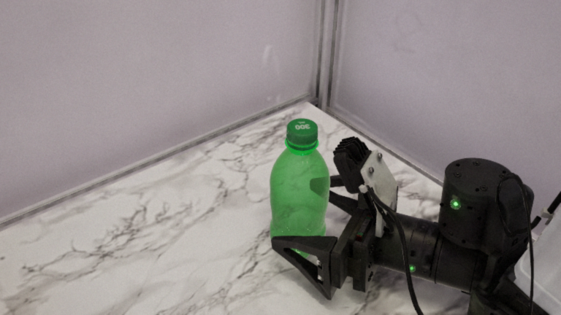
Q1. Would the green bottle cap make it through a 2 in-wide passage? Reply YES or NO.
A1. YES.

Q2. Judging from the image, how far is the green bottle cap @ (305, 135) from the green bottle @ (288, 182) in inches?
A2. 2.0

